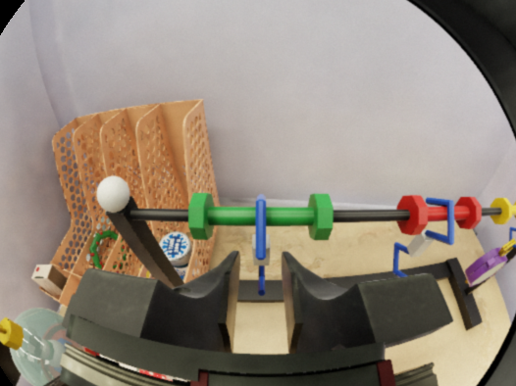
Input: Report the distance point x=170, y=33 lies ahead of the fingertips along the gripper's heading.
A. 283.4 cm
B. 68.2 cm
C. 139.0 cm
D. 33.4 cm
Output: D
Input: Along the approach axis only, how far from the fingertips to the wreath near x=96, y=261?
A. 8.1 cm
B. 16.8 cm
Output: A
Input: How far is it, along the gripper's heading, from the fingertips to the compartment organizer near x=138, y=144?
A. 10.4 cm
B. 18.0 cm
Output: B
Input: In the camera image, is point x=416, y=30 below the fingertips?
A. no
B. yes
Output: A
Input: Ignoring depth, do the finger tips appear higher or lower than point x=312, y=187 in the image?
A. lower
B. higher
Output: A
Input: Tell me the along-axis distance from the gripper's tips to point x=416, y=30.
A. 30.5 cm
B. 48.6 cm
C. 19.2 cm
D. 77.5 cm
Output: A
